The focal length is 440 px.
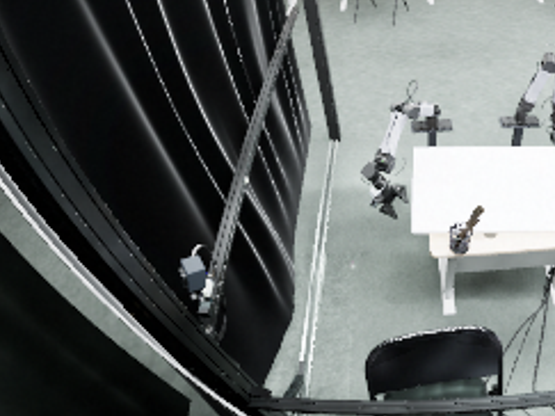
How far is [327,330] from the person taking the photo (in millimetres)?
2145

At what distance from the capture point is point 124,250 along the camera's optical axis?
77.1 centimetres

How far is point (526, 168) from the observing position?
1698 millimetres

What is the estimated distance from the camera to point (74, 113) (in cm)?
94.1

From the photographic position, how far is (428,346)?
1.23m

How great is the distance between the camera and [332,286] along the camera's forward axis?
230.9cm

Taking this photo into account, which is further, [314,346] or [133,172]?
[314,346]

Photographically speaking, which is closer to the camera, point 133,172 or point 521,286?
point 133,172

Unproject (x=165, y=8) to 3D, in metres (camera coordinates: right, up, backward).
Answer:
(-0.388, 0.634, -1.291)

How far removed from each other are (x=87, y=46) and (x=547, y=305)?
7.236 ft

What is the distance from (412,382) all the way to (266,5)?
6.211 ft

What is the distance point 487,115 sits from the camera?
290.7cm

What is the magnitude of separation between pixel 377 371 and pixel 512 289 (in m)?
1.14

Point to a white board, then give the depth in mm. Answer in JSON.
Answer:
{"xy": [540, 184], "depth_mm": 1620}

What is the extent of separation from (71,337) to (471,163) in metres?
1.75

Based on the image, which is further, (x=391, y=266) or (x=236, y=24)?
(x=391, y=266)

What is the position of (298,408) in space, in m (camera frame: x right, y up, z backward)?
(0.041, -0.597, -1.216)

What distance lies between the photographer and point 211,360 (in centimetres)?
106.0
